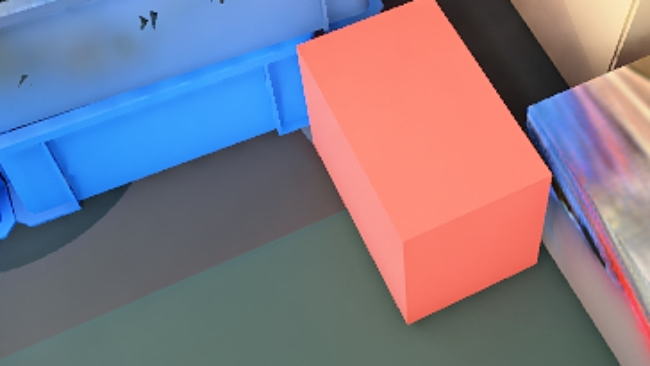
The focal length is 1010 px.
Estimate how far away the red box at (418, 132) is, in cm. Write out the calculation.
Actual span ≈ 15.8 cm
Endpoints: (361, 21), (496, 282)
Span in pixels = sqrt((496 - 361)^2 + (282 - 21)^2) = 294 px
Depth = focal length * actual span / span in pixels = 1010 * 15.8 / 294 = 54.3 cm
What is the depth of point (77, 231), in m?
0.578
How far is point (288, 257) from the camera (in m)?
0.566
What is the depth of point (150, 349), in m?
0.535
